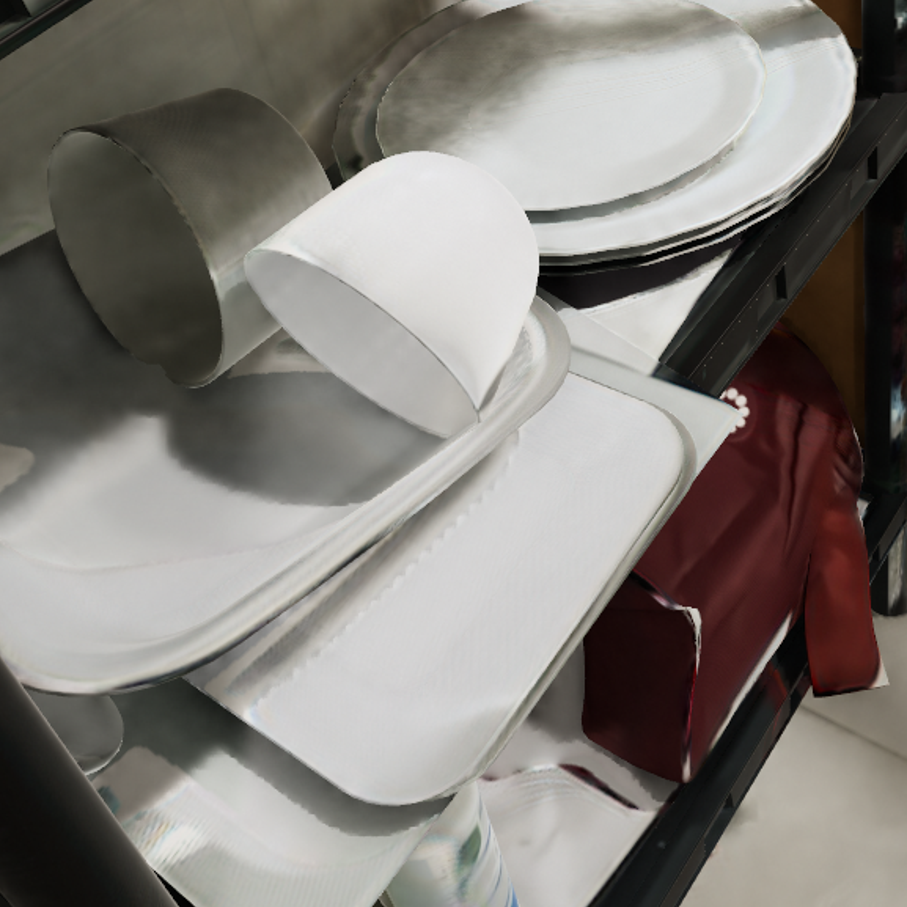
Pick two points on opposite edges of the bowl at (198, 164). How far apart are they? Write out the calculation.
Actual span ≈ 10.8 cm
Edges: (125, 114), (272, 334)
Span in pixels = sqrt((272 - 125)^2 + (334 - 114)^2) = 265 px
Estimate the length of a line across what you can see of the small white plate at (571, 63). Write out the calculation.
Actual span ≈ 20.8 cm
Edges: (376, 133), (766, 68)
Span in pixels = sqrt((766 - 376)^2 + (133 - 68)^2) = 395 px
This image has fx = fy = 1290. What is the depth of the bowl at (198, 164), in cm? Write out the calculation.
Distance from the camera = focal length * actual span / span in pixels = 1290 * 10.8 / 265 = 52.6 cm
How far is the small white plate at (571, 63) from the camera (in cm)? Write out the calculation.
Distance from the camera = focal length * actual span / span in pixels = 1290 * 20.8 / 395 = 67.9 cm
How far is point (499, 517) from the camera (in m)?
0.511
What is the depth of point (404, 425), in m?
0.536
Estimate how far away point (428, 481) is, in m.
0.449
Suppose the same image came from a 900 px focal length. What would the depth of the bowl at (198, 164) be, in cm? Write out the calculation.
Distance from the camera = focal length * actual span / span in pixels = 900 * 10.8 / 265 = 36.7 cm
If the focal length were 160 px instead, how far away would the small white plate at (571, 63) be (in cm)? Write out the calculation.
Distance from the camera = focal length * actual span / span in pixels = 160 * 20.8 / 395 = 8.4 cm
